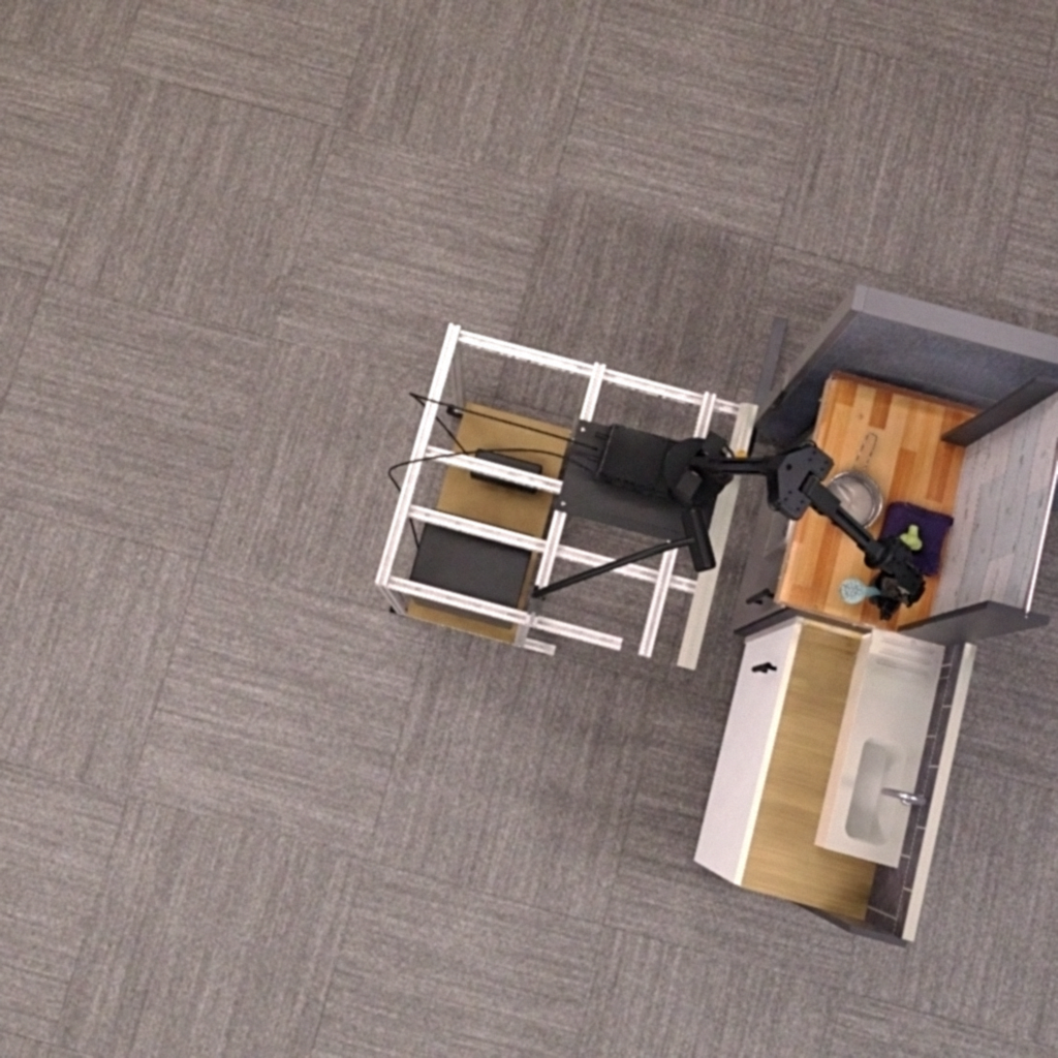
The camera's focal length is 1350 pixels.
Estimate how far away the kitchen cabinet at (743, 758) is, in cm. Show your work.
True span ≈ 45.4 cm
Endpoints: (717, 873), (773, 632)
Span in pixels = √((773 − 717)² + (873 − 632)²) = 247 px
Distance = focal length × true span / span in pixels = 1350 × 45.4 / 247 = 248.1 cm
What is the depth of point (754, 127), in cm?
301.1
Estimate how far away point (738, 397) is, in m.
2.913
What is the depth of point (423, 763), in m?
2.774
